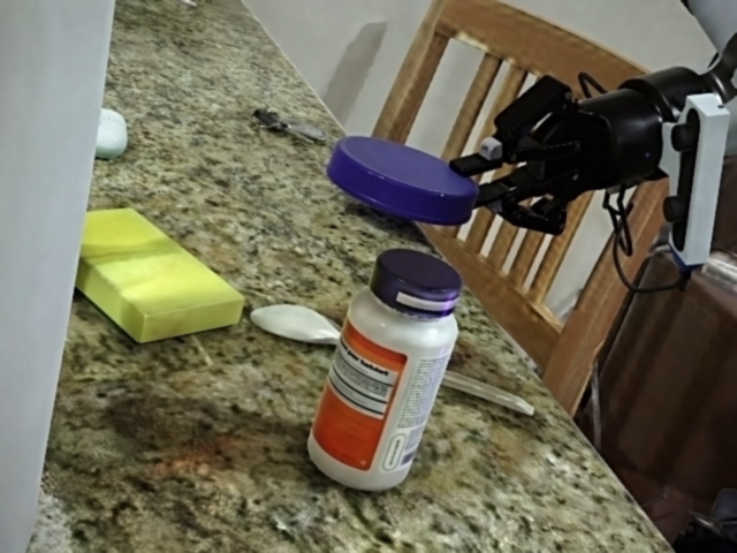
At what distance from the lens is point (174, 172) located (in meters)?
0.781

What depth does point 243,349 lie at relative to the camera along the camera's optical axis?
584 millimetres

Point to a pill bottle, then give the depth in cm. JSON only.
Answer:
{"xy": [387, 370], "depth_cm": 46.9}

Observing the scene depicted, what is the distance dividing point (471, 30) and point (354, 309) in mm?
1051

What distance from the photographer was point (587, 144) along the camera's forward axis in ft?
2.849

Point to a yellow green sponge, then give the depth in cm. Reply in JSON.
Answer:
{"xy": [185, 290], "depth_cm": 57.9}

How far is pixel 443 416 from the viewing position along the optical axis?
0.580m

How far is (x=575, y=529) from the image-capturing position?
52.0 centimetres

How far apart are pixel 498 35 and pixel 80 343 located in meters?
1.010

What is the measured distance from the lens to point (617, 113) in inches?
33.78

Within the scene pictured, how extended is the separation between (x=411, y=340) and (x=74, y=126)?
0.180 metres

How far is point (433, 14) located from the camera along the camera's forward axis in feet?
4.899

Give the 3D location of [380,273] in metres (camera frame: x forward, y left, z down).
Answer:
(0.466, -0.005, -0.001)

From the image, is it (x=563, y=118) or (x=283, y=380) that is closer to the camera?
(x=283, y=380)

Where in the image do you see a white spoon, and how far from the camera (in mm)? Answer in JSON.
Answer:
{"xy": [283, 317], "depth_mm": 606}

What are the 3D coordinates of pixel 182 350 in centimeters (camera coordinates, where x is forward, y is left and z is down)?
(56.5, 9.7, 3.9)

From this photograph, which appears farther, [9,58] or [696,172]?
[696,172]

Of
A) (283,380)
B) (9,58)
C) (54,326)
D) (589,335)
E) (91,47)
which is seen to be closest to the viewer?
(9,58)

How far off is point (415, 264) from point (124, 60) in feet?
1.961

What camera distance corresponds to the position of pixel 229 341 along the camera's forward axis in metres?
0.587
